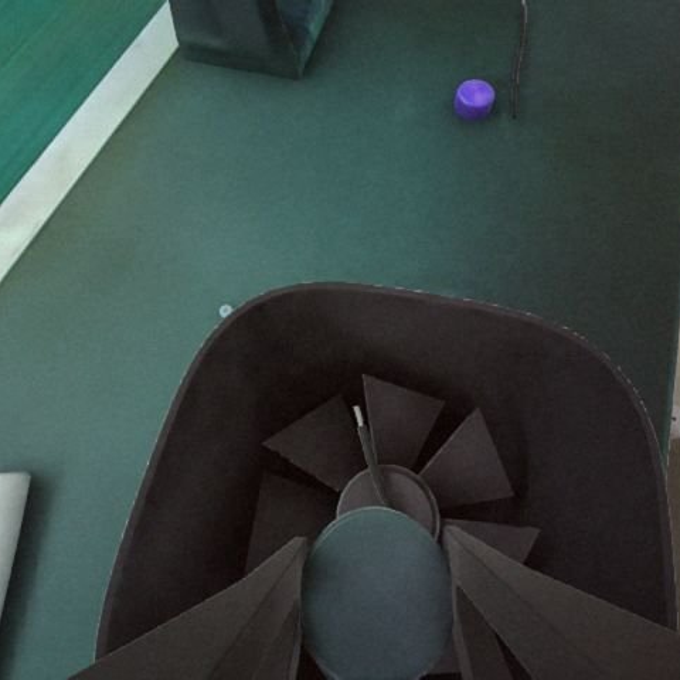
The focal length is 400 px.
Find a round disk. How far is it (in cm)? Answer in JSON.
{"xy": [366, 564], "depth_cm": 9.8}
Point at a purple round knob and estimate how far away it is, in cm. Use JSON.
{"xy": [471, 97], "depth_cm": 28.2}
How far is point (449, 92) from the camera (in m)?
0.300
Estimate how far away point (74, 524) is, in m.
0.200
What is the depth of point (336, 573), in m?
0.098
